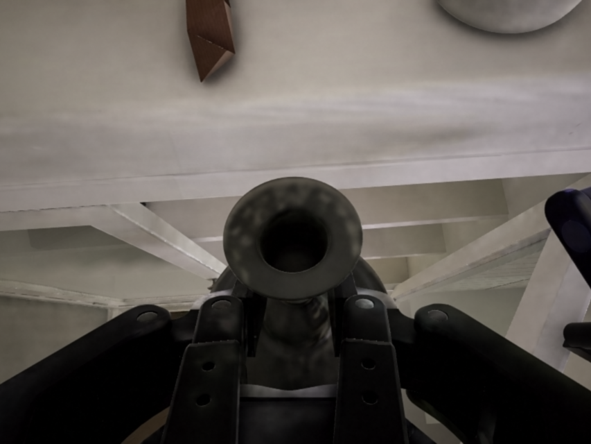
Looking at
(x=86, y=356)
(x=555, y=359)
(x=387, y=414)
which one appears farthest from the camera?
(x=555, y=359)

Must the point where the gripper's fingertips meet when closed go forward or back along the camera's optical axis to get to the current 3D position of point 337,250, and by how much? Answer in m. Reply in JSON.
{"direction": "back", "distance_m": 0.039}

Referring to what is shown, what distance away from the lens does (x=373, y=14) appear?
21.2 cm

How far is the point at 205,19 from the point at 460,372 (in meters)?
0.195

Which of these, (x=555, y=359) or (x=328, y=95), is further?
(x=555, y=359)

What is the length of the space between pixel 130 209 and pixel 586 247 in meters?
0.385

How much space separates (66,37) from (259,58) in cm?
11.4

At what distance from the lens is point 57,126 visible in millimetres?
210

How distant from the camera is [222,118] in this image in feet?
0.682

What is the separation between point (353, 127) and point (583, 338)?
0.688 ft

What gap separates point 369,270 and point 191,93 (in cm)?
13.5

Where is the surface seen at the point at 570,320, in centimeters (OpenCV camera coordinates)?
(22.4, 8.0, 29.7)

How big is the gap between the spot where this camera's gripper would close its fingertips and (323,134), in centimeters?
10.9

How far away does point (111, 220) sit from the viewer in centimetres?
39.0

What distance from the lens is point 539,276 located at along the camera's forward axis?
1.134 ft

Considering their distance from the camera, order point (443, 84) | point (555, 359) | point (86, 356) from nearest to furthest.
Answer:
1. point (86, 356)
2. point (443, 84)
3. point (555, 359)

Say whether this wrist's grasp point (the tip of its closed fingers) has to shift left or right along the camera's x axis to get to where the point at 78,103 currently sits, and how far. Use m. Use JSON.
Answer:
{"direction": "left", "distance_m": 0.118}

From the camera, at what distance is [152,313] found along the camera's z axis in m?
0.101

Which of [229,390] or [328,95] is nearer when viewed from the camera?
[229,390]

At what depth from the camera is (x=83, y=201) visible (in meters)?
0.334

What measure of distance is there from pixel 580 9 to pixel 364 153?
0.470ft

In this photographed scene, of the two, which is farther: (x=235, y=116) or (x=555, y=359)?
(x=555, y=359)

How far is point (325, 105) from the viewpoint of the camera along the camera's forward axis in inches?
7.96

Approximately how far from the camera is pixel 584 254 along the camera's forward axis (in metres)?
0.206

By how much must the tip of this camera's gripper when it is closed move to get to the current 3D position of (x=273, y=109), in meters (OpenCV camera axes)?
(-0.013, -0.083, 0.053)

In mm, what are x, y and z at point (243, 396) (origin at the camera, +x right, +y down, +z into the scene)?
(-10, 35, 76)

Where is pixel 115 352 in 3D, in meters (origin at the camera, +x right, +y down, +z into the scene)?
(-0.042, 0.030, 0.088)
